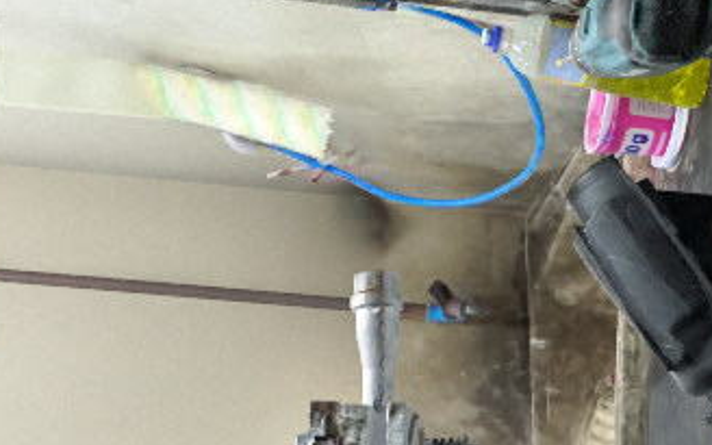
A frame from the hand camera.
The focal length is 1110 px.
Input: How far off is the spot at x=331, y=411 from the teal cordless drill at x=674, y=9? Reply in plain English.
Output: Going straight from the teal cordless drill at x=674, y=9 to the spot at x=331, y=411 covers 257 millimetres.
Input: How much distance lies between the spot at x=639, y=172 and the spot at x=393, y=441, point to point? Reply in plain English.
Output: The estimated distance from the spot at x=393, y=441 to the spot at x=639, y=172 is 822 millimetres.
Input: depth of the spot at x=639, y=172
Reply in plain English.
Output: The distance from the camera to the spot at x=639, y=172 is 1176 millimetres.
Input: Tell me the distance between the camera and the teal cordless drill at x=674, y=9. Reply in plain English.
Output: The estimated depth of the teal cordless drill at x=674, y=9 from the camera is 527 millimetres.
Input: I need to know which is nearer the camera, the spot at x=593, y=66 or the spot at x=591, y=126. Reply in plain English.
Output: Between the spot at x=593, y=66 and the spot at x=591, y=126, the one more in the foreground is the spot at x=593, y=66.
